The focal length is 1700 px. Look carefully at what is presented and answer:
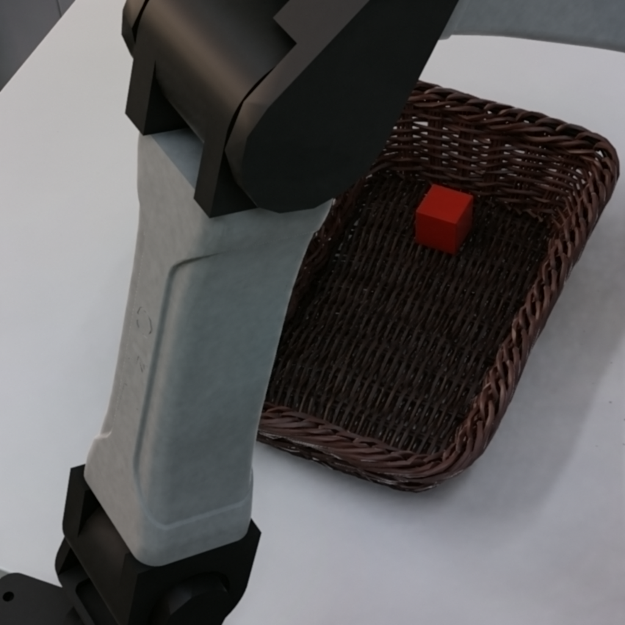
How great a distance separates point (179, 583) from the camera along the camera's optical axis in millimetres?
749

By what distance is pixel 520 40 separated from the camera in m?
1.276

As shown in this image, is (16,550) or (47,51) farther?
(47,51)

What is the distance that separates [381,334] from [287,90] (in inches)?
20.67

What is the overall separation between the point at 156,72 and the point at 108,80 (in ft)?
2.203

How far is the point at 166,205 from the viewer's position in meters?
0.632

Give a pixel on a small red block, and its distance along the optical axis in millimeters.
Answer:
(445, 210), 1102 millimeters

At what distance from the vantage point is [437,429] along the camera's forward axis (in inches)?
40.67

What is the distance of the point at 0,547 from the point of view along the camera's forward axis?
1.005m

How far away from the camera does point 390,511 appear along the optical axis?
3.304 ft

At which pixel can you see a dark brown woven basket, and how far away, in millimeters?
(516, 349), 993 millimeters

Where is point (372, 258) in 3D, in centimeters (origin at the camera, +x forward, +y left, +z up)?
(111.8, -3.9, 3.5)

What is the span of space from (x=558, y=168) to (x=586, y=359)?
0.134 m

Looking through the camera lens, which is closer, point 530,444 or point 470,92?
point 530,444

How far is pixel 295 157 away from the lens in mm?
585

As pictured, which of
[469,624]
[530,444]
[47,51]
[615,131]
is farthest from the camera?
[47,51]

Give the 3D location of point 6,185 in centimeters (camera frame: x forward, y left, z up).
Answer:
(120.3, 21.6, 8.9)

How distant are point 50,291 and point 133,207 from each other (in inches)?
3.56

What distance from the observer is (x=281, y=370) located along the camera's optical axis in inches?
42.57
